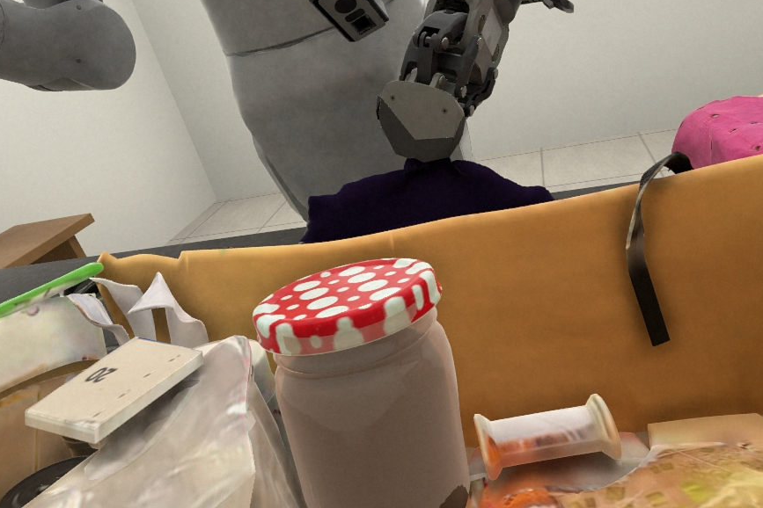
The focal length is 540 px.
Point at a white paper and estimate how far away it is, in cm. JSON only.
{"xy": [194, 337], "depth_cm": 22.5}
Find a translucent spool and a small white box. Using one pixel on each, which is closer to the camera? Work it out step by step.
Translucent spool: at (596, 418), depth ≈ 18.3 cm
Small white box: at (150, 370), depth ≈ 15.5 cm
Depths: 15.5 < 18.3
Closer to the camera: small white box
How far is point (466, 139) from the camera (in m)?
0.70
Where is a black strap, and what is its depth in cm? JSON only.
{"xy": [657, 333], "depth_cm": 20.6}
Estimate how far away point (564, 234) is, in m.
0.21
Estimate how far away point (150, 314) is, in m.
0.22
